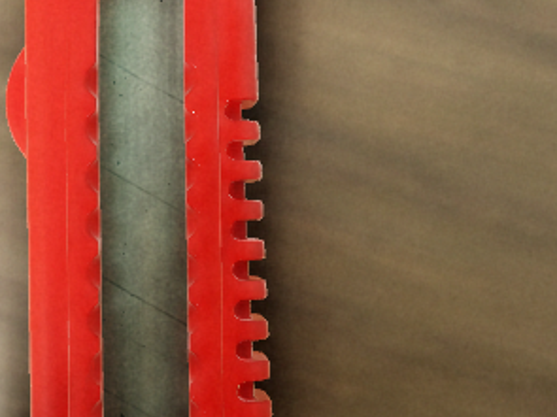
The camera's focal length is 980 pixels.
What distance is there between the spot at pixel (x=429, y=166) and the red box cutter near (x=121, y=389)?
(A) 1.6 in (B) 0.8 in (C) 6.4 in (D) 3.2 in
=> A
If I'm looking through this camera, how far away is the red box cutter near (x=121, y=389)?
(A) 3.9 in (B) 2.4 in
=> A
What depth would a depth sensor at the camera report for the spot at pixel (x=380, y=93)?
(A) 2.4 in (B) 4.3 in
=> B
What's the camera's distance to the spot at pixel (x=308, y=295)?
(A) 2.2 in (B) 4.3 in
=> B
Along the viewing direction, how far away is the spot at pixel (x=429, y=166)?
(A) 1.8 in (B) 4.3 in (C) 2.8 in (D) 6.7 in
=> B
